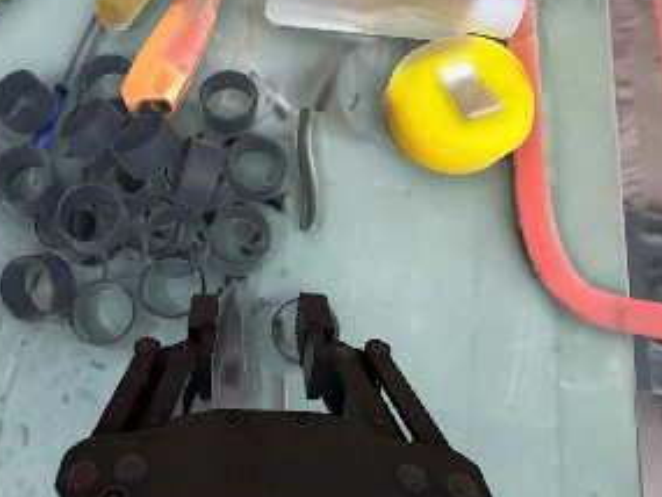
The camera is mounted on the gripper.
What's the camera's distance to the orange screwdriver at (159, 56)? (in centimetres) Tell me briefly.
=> 22.3 centimeters from the camera.
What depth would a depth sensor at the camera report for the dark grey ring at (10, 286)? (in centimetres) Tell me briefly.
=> Roughly 20.6 centimeters from the viewpoint.
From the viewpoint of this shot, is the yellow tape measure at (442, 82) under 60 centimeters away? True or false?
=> True.
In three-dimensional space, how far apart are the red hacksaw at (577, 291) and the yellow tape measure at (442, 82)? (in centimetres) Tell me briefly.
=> About 11.3 centimeters.
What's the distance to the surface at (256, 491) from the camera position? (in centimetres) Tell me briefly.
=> I'd say 10.6 centimeters.
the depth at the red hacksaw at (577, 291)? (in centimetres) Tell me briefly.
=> 26.1 centimeters from the camera.
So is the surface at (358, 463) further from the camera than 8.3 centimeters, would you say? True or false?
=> True.
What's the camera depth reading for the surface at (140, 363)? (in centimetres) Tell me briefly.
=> It's 13.3 centimeters away.
